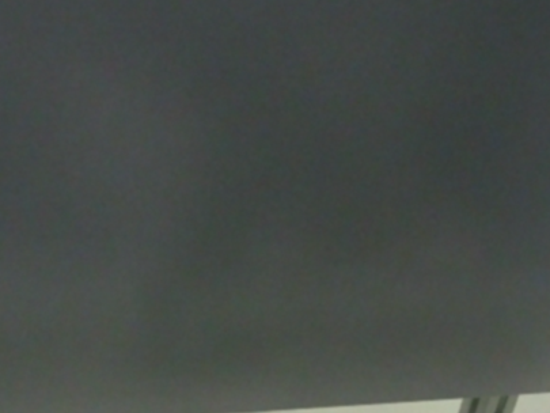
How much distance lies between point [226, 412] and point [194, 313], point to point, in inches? ~4.7 inches
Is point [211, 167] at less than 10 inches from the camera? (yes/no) no
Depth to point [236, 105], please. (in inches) ~20.2 inches
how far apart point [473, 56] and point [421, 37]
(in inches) ~2.1 inches
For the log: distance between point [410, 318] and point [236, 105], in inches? ~11.2 inches
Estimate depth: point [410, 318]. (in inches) ~26.2 inches
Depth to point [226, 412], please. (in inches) ~25.5 inches
